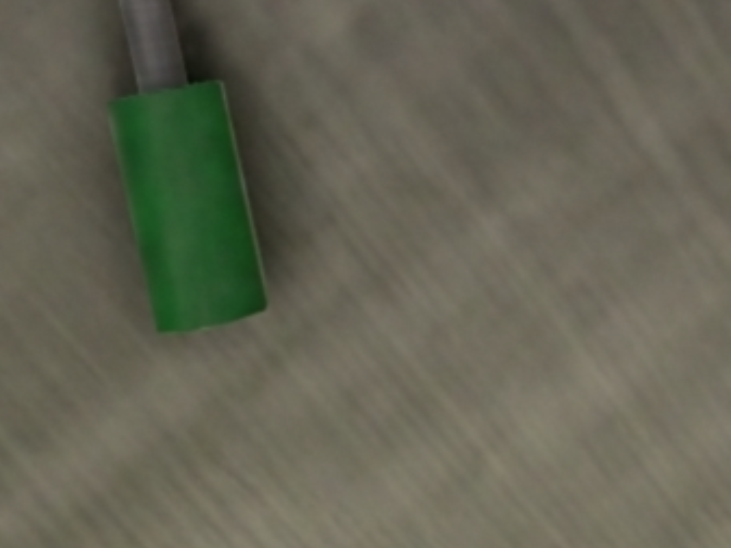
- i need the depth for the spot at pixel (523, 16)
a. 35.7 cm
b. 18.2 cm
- b
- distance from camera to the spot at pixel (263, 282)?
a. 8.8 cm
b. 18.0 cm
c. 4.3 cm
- b
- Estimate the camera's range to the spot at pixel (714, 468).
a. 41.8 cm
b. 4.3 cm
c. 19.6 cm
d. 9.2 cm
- c
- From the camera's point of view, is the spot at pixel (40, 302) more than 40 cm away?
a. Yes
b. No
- b
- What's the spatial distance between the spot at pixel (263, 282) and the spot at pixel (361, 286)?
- 1.6 cm.
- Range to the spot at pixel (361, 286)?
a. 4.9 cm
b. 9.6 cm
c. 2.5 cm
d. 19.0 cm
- d
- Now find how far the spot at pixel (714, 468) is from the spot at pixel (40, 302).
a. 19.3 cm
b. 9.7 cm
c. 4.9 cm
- b
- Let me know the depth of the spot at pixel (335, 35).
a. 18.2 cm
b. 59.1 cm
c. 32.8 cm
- a
